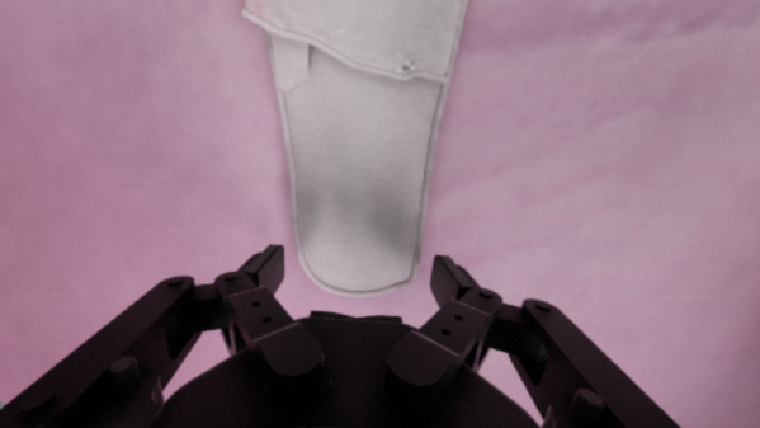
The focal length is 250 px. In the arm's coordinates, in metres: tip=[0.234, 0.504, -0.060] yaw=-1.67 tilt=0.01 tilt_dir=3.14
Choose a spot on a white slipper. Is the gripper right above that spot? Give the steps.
White slipper: pixel (355, 221)
Spot straight below the gripper: (358, 254)
Error right in the image ≈ -0.003 m
Error up in the image ≈ 0.021 m
Image right, in the arm's axes = (cos(yaw), sin(yaw)) = (cos(-1.67), sin(-1.67)) = (-0.099, -0.995)
Image up, in the arm's axes = (-sin(yaw), cos(yaw)) = (0.995, -0.099)
Move = error right · image right + error up · image up = -0.003 · (-0.099, -0.995) + 0.021 · (0.995, -0.099) = (0.021, 0.001) m
New position = tip + move = (0.234, 0.504) + (0.021, 0.001) = (0.255, 0.505) m
Length of the move = √(0.021² + 0.001²) = 0.021 m
Lined up (within 0.02 m)? 0.021 ≥ 0.02, so no
